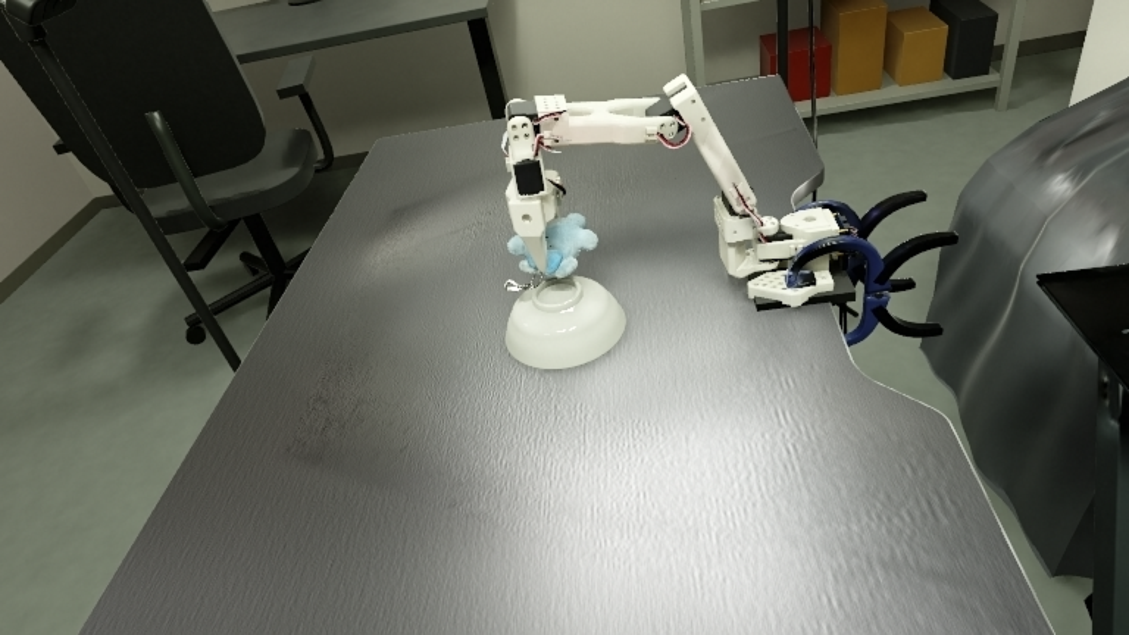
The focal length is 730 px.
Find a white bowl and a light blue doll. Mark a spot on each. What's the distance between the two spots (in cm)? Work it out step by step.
White bowl: pixel (579, 312), depth ≈ 76.7 cm
Light blue doll: pixel (562, 244), depth ≈ 76.6 cm
Gap in the image plane ≈ 7.4 cm
Depth gap = 76.7 − 76.6 = 0.1 cm
Total distance = √(gap in the image plane² + depth gap²) = √(7.4² + 0.1²) = 7.4 cm
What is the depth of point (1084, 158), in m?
1.291
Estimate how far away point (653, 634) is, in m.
0.523
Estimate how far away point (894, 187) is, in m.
2.243
